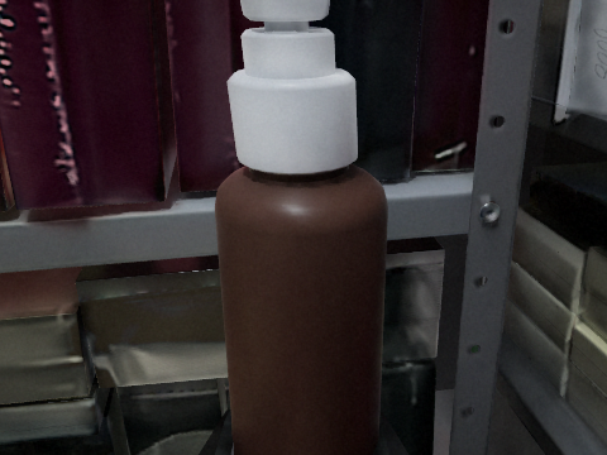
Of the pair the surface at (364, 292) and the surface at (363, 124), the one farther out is the surface at (363, 124).
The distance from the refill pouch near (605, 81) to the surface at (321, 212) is 52cm.
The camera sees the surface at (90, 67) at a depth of 30cm.
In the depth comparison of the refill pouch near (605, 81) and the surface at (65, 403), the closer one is the surface at (65, 403).
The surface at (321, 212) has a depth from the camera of 10cm.
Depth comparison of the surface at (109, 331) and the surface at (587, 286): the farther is the surface at (587, 286).
